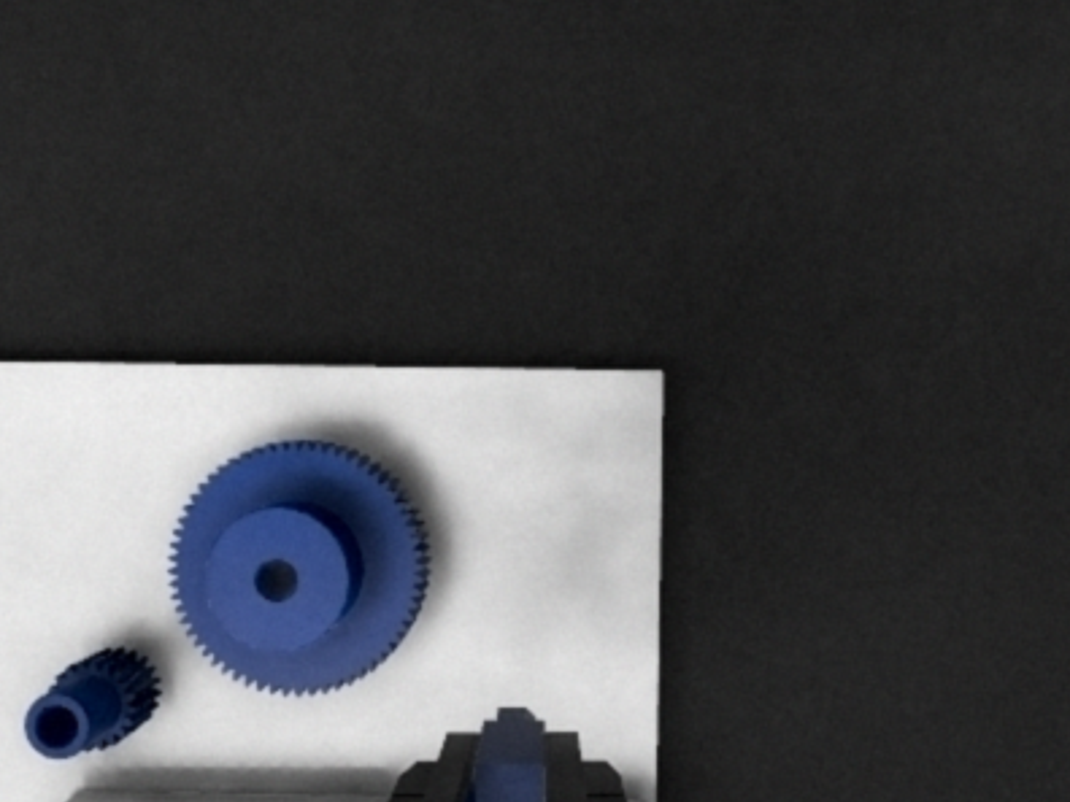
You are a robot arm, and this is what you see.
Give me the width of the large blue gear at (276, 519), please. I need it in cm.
6.2 centimeters

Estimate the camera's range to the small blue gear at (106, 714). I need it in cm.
14.5 centimeters

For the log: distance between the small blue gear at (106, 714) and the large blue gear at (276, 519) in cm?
6.3 centimeters

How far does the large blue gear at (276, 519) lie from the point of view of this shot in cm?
13.9 centimeters

